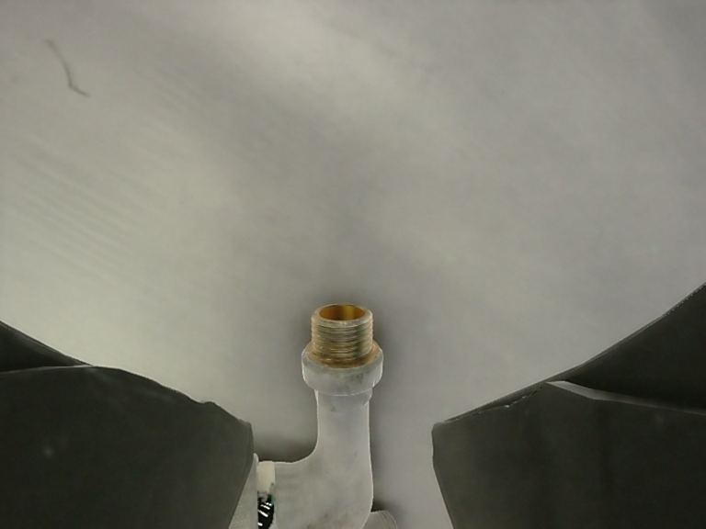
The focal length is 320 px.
What's the camera depth reading for the surface at [438, 134]?
[1] 176mm
[2] 273mm
[3] 113mm
Answer: 3
Looking at this photo, is the surface at [660, 131] or the surface at [34, 100] farther from where the picture was taken?
[1] the surface at [660, 131]
[2] the surface at [34, 100]
Answer: 1
How far apart, point to point, are the surface at [502, 46] and the surface at [660, 131]?
[1] 146mm
[2] 72mm
[3] 298mm
Answer: 2
